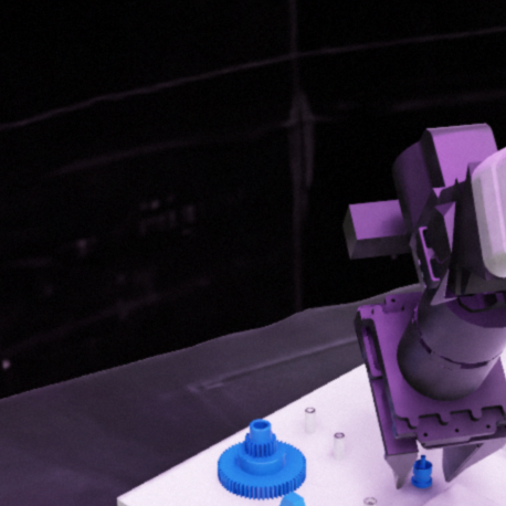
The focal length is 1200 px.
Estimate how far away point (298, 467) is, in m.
0.827
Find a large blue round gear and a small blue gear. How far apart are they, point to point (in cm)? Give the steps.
Large blue round gear: at (231, 472), depth ≈ 82.5 cm
Small blue gear: at (262, 446), depth ≈ 81.4 cm
Difference across the image ≈ 2.8 cm
Depth difference = 82.5 − 81.4 = 1.1 cm
Total distance = √(difference across the image² + depth difference²) = √(2.8² + 1.1²) = 3.0 cm
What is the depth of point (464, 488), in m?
0.803
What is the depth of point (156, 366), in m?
0.981
